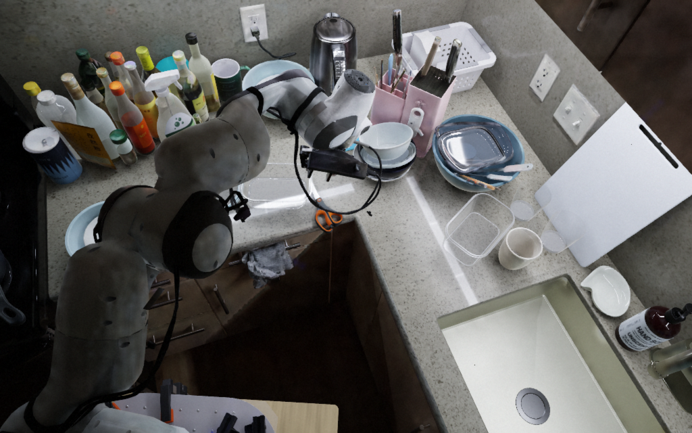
### Where along the depth axis is pixel (601, 135), counting from the camera (m)?
approximately 1.10 m

### i need the depth for the clear lid at pixel (475, 155)
Answer in m.
approximately 1.25 m

### The clear container at pixel (484, 221) and pixel (261, 392): which of them is farther from the lens?
pixel (261, 392)

